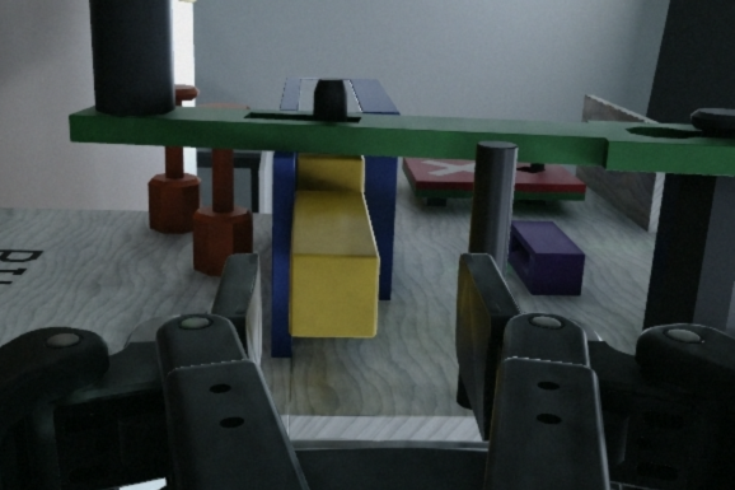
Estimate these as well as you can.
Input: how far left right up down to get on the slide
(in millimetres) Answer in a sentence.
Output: In the plane normal to the approach direction, the tool must move to align with the slide by 5 millimetres left and 3 millimetres up.
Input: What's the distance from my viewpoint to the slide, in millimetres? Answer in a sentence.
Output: As far as I can tell, the slide is 223 millimetres from the camera.
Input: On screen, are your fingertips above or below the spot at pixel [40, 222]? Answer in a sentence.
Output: The fingertips appear below the spot at pixel [40, 222] in the picture.
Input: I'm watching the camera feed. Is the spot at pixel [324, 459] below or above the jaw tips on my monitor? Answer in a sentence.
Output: In the frame, the spot at pixel [324, 459] is below the jaw tips.
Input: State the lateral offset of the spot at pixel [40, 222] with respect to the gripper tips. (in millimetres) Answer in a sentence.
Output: For the fingers to line up with the spot at pixel [40, 222], the hand should shift 135 millimetres left.
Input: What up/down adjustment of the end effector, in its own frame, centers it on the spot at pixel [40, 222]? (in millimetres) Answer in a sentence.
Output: In the gripper frame, the vertical correction needed to align with the spot at pixel [40, 222] is 44 millimetres down.
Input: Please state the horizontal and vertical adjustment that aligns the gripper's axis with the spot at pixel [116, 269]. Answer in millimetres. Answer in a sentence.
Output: Aligning the claw with the spot at pixel [116, 269] in the gripper's own frame takes 87 millimetres left and 45 millimetres down.
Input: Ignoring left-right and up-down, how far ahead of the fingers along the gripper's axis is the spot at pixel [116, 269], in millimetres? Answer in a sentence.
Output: The remaining forward travel before the fingers are even with the spot at pixel [116, 269] is 148 millimetres.
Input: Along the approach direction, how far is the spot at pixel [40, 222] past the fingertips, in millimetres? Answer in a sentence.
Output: The approach-axis offset between the TCP and the spot at pixel [40, 222] is 210 millimetres.
